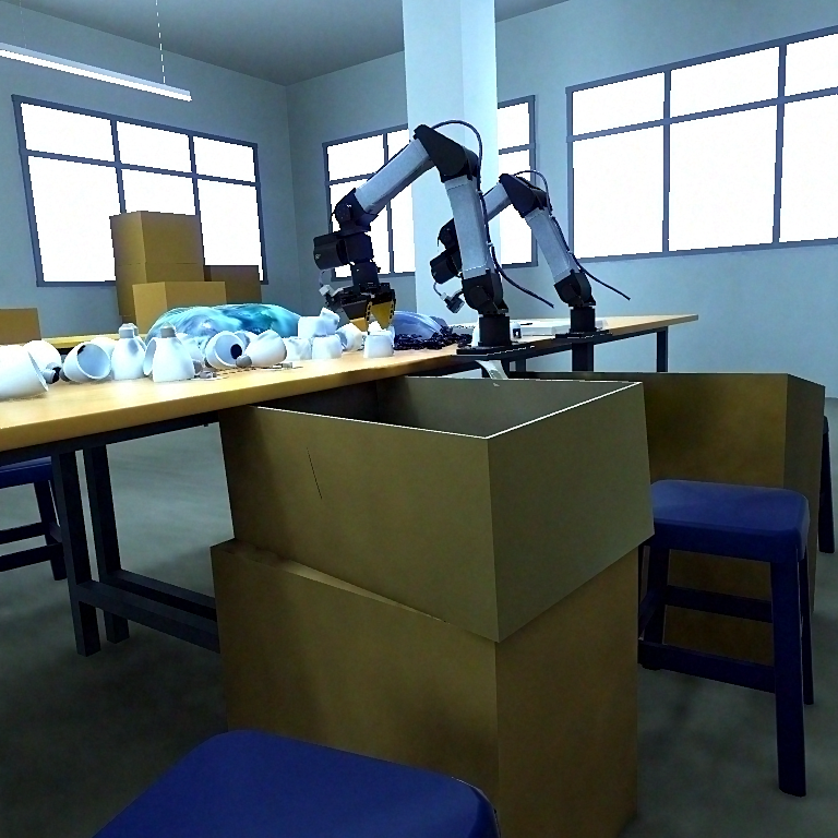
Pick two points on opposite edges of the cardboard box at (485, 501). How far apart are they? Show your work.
Real size: about 66.0 cm
Endpoints: (233, 535), (650, 479)
Size in pixels = sqrt((650 - 233)^2 + (535 - 479)^2) = 421 px
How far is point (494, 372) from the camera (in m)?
1.258
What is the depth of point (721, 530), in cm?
117.8
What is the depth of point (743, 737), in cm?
132.0
